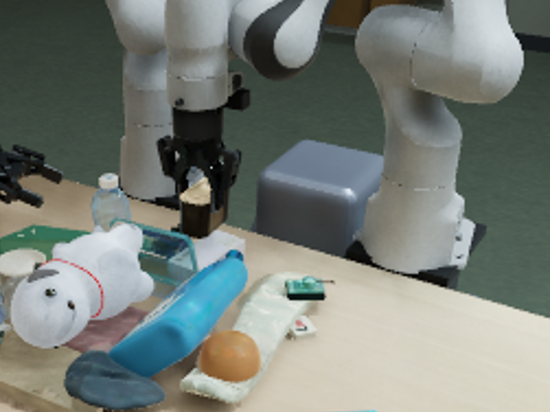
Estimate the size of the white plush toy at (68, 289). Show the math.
True span ≈ 21.6 cm
Opposite edges: (10, 322), (139, 249)
Apparent span = √((139 − 10)² + (322 − 249)²) = 148 px
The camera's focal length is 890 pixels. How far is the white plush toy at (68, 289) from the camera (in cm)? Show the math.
Distance from the camera = focal length × true span / apparent span = 890 × 21.6 / 148 = 129.9 cm
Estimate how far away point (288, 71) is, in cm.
117.3
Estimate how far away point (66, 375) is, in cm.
116.7
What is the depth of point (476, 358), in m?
1.220
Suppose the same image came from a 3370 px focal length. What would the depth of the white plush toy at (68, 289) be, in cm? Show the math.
Distance from the camera = focal length × true span / apparent span = 3370 × 21.6 / 148 = 491.8 cm
